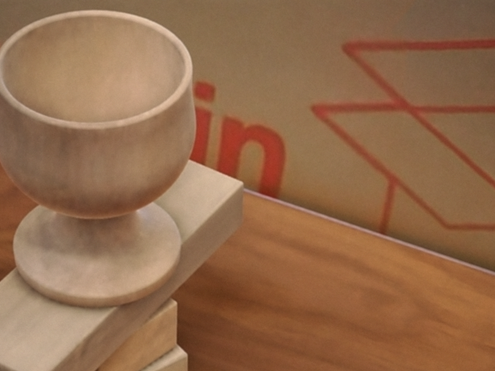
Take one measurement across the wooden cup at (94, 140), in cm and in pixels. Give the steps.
Actual size ≈ 7.1 cm
Endpoints: (94, 10), (94, 306)
Size in the image = 306 - 10 = 296 px
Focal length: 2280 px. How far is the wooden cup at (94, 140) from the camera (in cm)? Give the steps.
Distance = focal length * actual size / size in the image = 2280 * 7.1 / 296 = 54.7 cm
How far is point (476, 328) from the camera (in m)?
0.64
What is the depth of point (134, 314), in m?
0.56
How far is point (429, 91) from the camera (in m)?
0.66
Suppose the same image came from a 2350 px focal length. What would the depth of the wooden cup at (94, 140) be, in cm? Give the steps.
Distance = focal length * actual size / size in the image = 2350 * 7.1 / 296 = 56.4 cm
